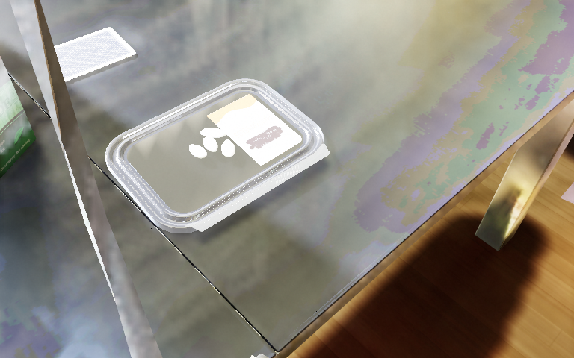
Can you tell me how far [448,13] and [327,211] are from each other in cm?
34.8

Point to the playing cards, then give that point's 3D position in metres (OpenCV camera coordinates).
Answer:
[109, 50], at (-0.191, -0.138, 0.580)

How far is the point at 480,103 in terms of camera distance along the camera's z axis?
1.782 feet

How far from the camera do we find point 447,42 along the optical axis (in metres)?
0.612

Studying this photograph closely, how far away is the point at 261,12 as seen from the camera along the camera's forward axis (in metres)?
0.642

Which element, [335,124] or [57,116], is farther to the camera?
[335,124]

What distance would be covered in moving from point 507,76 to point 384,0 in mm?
185

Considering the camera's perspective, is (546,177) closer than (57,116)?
No

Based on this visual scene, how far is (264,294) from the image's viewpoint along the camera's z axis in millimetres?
394

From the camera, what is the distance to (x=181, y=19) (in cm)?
62.8

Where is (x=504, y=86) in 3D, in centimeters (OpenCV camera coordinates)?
(22.6, -9.7, 56.3)

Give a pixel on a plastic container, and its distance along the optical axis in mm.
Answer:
[193,188], 453 mm

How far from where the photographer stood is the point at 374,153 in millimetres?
492

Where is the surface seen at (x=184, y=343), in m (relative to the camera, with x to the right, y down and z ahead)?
(-0.069, 0.112, 0.367)

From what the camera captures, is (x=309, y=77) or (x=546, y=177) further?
(x=546, y=177)

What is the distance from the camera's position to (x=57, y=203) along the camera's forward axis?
443 millimetres

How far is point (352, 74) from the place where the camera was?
22.35 inches

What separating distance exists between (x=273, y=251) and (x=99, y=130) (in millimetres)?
209

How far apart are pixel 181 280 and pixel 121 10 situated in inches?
14.97
